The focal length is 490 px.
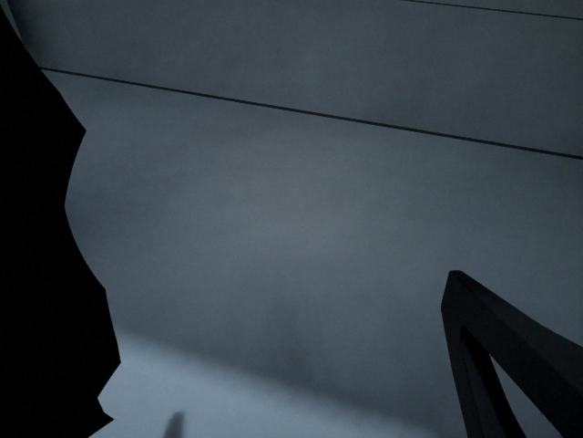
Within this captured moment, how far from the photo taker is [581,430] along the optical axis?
72 mm

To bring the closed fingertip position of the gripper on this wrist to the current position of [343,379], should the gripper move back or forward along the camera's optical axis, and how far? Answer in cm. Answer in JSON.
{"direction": "forward", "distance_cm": 8.0}

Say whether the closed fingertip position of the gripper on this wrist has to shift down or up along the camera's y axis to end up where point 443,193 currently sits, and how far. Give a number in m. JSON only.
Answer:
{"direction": "up", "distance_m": 0.034}

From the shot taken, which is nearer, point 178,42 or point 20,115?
point 20,115

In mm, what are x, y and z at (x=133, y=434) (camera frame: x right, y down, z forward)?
(-63, 86, 193)

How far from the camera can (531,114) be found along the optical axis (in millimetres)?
317

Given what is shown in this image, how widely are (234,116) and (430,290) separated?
20.8 cm

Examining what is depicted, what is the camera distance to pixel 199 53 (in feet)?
1.229

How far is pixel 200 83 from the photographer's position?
0.392m

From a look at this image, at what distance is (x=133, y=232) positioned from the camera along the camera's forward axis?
0.280 m

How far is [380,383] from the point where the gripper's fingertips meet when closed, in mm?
105

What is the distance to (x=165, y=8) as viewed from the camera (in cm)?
36.0

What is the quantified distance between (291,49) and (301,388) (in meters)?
0.238

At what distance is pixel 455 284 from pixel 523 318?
0.025m

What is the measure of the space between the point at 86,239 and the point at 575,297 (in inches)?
10.25

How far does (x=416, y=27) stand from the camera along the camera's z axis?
307mm

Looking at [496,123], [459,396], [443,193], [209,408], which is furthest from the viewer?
[496,123]

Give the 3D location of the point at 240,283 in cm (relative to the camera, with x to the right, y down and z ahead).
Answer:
(-2.7, 3.3, 25.0)

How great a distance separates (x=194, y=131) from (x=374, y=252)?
17.2 centimetres

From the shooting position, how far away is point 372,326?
0.752 ft

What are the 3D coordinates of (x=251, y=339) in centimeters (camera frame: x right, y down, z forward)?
(-1.8, 5.6, 22.5)

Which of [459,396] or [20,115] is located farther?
[459,396]

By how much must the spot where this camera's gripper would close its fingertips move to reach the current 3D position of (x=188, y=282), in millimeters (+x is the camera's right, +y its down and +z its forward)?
(-45, 14, 122)

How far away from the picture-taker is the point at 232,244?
27.2cm

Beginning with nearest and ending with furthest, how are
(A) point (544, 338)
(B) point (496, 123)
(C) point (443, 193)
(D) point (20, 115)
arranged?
1. (D) point (20, 115)
2. (A) point (544, 338)
3. (C) point (443, 193)
4. (B) point (496, 123)

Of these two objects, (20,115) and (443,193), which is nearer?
(20,115)

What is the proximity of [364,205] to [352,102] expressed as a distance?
99 mm
